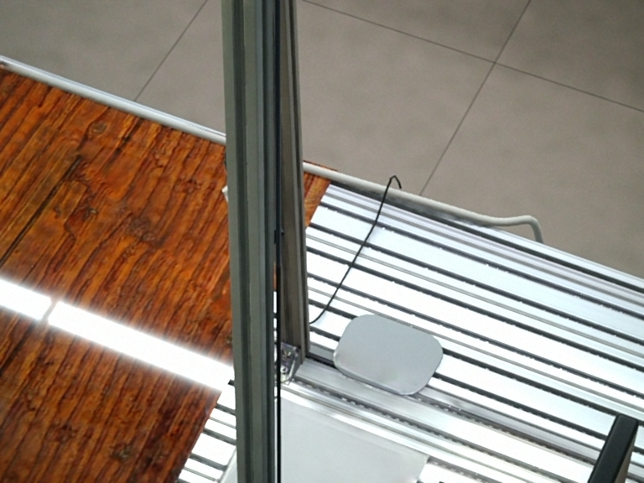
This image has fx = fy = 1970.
the point at [42, 339] distance from viewpoint	2.5 meters
the grey rounded plate located at [377, 351] depth estimate	2.5 meters
the point at [637, 274] or the point at [356, 225] nearer camera	the point at [356, 225]
the point at [542, 394] z-depth	2.5 meters
measured distance the point at [356, 225] to the grey rounded plate located at [377, 351]	0.2 meters
the point at [54, 256]-the point at [517, 198] closer to camera	the point at [54, 256]
camera-to-point at [194, 210] distance	2.7 meters
